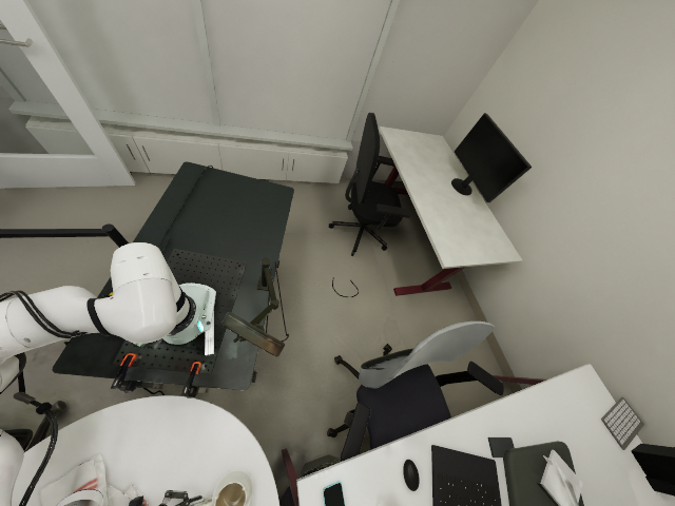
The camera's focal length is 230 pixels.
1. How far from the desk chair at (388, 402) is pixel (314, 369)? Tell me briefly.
Best guess: 0.624 metres.
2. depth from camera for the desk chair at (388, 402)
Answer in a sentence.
That's 1.251 metres.
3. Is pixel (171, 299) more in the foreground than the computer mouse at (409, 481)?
yes
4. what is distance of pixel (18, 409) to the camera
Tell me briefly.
Roughly 1.223 metres from the viewpoint.
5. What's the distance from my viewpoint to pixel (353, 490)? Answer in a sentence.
It's roughly 0.854 metres from the lens.
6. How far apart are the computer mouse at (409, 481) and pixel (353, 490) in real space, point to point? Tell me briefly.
~0.219 metres
